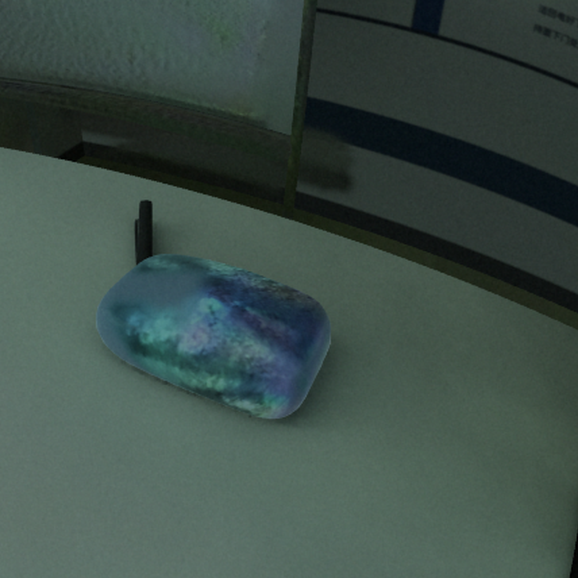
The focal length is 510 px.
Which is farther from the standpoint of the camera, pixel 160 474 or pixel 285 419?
pixel 285 419

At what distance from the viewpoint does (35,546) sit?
0.993ft

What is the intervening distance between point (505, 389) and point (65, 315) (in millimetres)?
447

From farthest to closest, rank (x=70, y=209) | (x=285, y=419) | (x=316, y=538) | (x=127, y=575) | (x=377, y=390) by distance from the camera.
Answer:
(x=70, y=209)
(x=377, y=390)
(x=285, y=419)
(x=316, y=538)
(x=127, y=575)

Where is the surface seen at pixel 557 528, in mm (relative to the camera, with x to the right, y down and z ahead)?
(236, 192, 365)

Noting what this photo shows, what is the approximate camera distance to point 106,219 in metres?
0.613

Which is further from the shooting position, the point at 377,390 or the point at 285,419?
the point at 377,390

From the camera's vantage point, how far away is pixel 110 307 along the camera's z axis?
1.369 feet

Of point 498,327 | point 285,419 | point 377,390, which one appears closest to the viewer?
point 285,419

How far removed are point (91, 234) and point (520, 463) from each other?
1.733 ft

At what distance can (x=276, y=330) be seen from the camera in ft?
1.342

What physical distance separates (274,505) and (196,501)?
0.194ft

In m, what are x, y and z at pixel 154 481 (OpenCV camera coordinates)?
(-0.101, 0.145, 0.360)

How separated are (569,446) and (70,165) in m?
0.743

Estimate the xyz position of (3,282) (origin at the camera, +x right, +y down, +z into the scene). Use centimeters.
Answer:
(-31.3, -1.4, 50.8)

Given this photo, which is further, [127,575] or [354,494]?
[354,494]

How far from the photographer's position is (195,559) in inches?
12.49

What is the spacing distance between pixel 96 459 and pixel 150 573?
105 millimetres

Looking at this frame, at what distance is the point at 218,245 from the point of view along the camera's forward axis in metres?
0.592

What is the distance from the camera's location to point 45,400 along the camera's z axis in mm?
401

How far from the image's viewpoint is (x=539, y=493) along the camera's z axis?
0.390 m

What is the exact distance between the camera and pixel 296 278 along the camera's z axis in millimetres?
561

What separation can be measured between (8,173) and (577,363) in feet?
2.668
